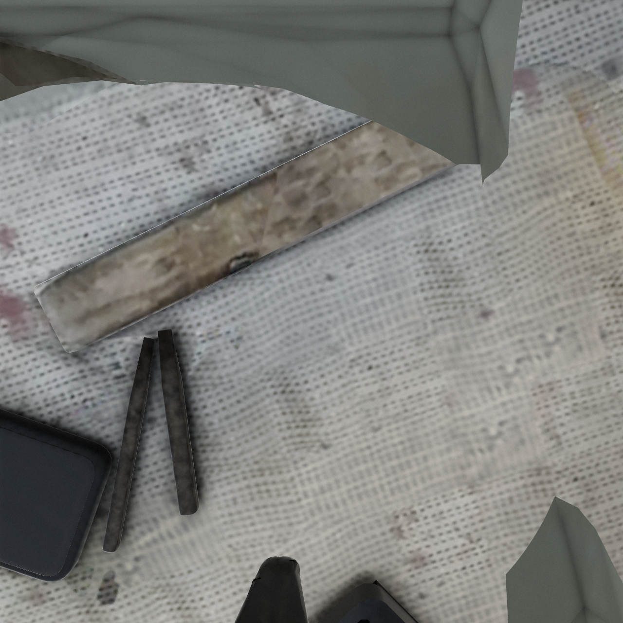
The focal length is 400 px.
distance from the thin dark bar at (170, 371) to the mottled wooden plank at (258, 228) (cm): 8.3
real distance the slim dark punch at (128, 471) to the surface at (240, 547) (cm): 7.2
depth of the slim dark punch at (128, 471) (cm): 20.0
